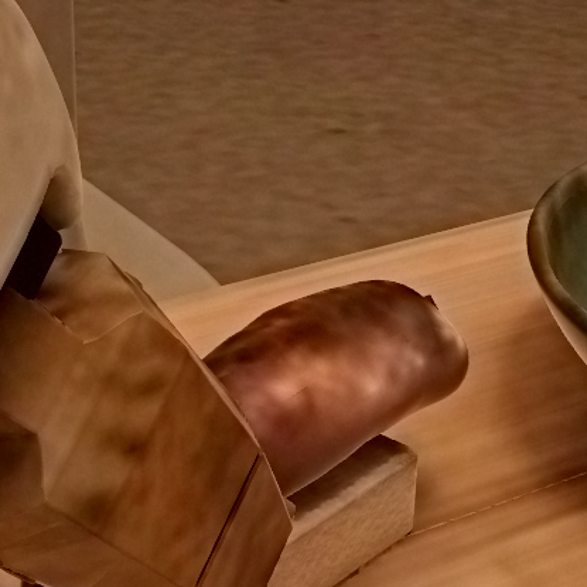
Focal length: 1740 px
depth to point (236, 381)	387 millimetres
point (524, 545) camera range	433 millimetres
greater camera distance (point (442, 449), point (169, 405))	point (442, 449)
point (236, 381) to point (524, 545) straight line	95 millimetres
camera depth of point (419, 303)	430 millimetres
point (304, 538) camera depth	396 millimetres
